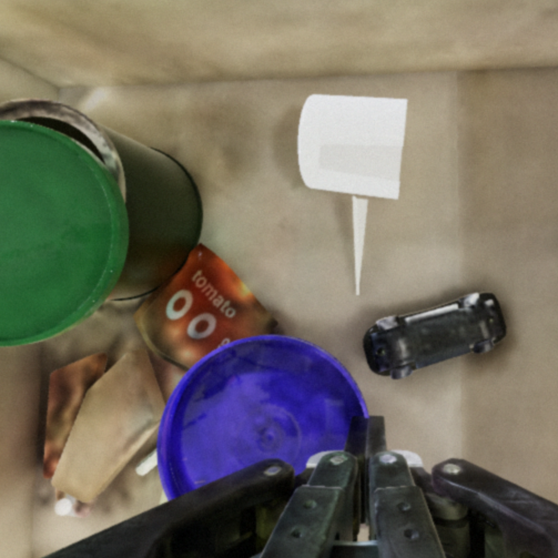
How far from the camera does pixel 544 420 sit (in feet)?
0.560

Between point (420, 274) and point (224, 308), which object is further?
point (224, 308)

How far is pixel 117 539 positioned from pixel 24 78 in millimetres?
237

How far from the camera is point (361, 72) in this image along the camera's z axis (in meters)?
0.196

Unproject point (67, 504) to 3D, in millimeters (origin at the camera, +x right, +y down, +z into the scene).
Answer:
(-96, 113, 247)

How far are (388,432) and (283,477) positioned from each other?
0.106m

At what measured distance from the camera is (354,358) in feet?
0.667

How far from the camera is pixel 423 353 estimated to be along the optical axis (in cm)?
17.3

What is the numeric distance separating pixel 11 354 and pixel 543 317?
277mm

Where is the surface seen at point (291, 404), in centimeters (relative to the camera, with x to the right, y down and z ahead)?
(1.2, 5.1, 16.7)

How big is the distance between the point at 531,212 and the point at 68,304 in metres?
0.215

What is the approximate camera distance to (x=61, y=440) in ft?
0.811

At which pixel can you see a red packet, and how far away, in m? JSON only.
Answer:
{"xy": [213, 305], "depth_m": 0.222}

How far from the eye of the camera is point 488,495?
0.088 meters

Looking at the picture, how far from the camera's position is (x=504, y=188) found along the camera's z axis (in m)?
0.174

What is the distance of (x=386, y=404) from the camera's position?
0.650 feet
